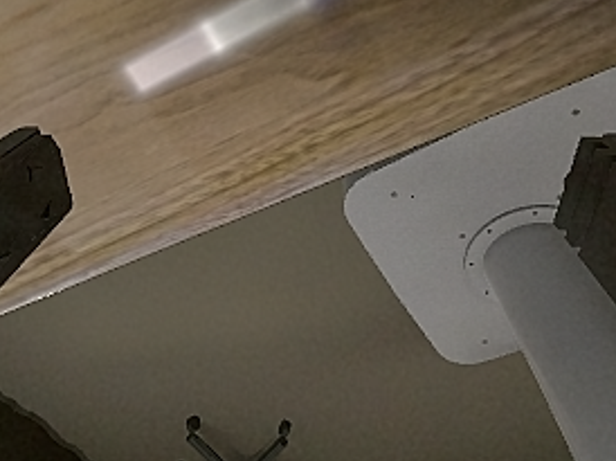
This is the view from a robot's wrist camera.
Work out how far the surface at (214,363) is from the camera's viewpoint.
Approx. 1.676 meters.
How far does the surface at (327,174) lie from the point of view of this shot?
Approx. 0.152 meters.
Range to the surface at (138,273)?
Approx. 1.415 meters.
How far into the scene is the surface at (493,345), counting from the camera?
Approx. 1.058 meters.
